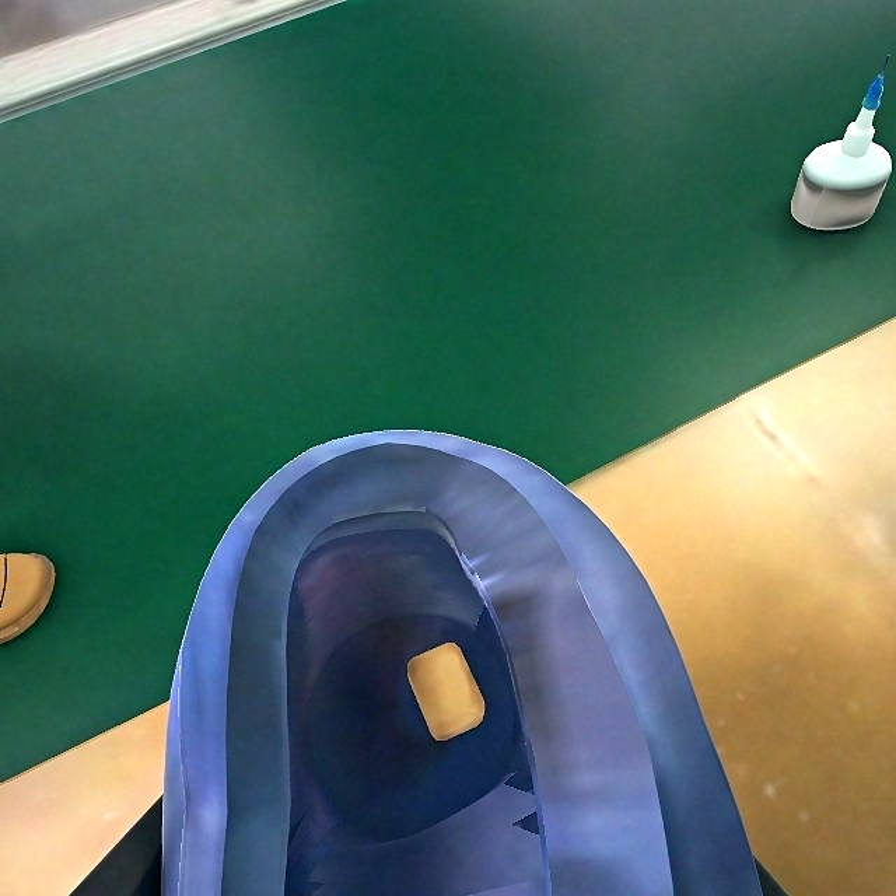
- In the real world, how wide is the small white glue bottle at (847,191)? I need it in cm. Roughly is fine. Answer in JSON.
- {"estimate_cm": 4}
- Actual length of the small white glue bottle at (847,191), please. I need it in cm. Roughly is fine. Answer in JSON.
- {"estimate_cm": 6}
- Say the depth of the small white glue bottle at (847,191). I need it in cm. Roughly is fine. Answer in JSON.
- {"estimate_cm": 49}
